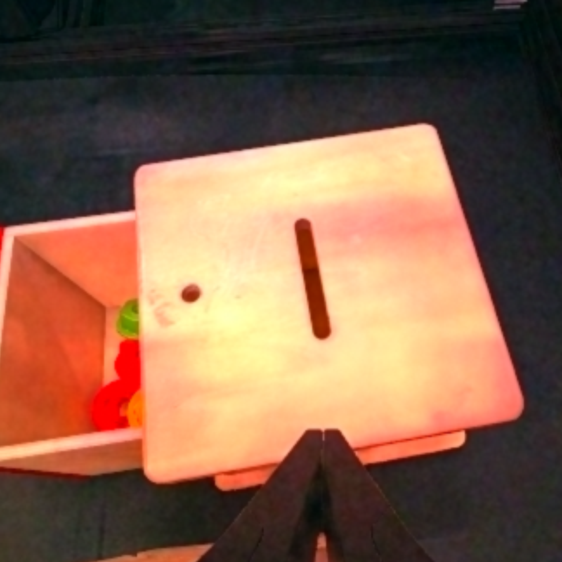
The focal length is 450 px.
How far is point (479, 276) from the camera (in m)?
0.195
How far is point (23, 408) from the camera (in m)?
0.211
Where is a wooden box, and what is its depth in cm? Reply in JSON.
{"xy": [373, 252], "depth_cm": 20.0}
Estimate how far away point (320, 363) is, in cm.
18.3
